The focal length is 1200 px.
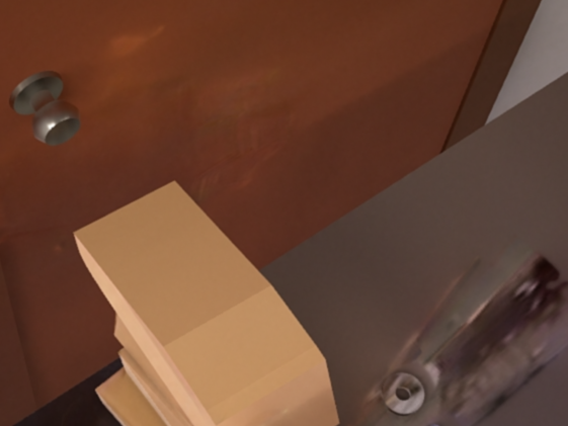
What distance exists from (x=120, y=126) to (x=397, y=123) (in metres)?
0.62

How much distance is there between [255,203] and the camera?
180.2 cm

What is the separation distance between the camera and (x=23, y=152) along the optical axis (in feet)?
4.28

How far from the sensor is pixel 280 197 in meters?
1.84

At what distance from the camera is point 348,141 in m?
1.82

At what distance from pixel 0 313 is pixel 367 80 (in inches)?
23.19

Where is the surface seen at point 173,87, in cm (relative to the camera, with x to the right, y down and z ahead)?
(-12.7, -14.4, 138.1)

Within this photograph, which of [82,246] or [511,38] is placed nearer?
[82,246]

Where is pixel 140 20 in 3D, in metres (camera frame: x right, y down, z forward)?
(-0.147, -0.197, 1.232)

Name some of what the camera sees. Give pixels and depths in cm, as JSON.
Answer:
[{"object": "cardboard boxes", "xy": [243, 405], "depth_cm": 99.3}, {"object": "cardboard box", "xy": [178, 422], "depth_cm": 116.4}]

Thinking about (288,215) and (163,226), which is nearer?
(163,226)

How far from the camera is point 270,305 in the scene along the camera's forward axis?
1.04m

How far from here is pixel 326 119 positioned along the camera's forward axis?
170.7 cm

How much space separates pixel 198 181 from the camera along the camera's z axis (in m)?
1.62

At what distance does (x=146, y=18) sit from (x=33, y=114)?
155 mm

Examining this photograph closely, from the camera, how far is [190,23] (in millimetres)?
1293

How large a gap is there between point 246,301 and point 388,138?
0.91 metres

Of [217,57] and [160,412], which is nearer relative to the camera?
[160,412]
